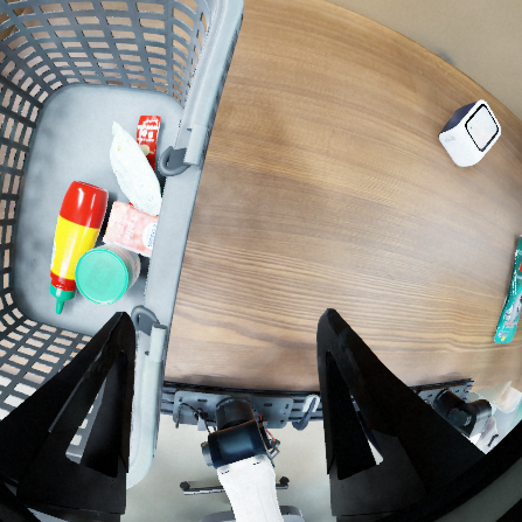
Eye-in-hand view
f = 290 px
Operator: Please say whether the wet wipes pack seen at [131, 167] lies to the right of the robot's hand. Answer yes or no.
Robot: no
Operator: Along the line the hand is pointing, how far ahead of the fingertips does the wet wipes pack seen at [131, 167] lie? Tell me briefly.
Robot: 9.6 inches forward.
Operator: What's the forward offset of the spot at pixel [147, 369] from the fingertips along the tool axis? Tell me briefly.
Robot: Around 0.3 inches to go.
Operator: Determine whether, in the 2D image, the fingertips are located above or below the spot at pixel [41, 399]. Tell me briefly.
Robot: In the 2D image, the fingertips are above the spot at pixel [41, 399].
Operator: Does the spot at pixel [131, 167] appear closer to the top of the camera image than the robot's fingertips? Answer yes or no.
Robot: Yes.
